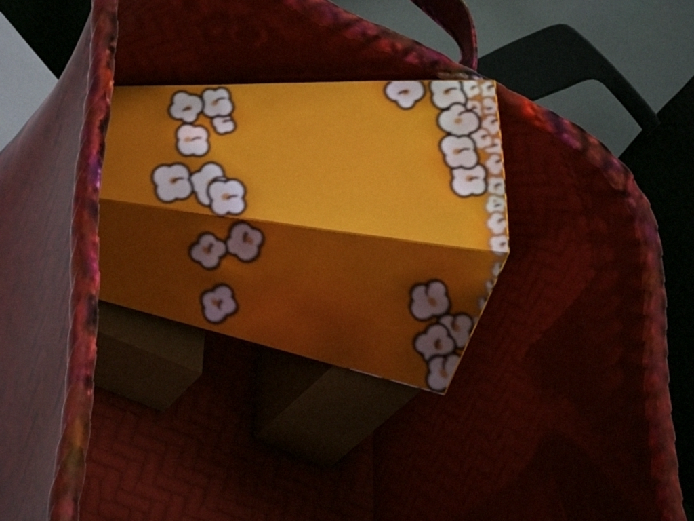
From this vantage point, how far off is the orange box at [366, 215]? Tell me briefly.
Looks like 72.0cm.
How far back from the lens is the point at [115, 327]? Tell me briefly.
76.6cm from the camera.
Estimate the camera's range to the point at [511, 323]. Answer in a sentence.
That's 83.1cm.
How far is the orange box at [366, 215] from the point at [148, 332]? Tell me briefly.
About 11.6cm apart.
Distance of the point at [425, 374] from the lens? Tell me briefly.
Approximately 77.4cm.
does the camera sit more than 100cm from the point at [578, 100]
Yep.
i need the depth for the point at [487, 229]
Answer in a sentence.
It's 72.1cm away.
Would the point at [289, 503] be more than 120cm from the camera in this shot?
Nope.
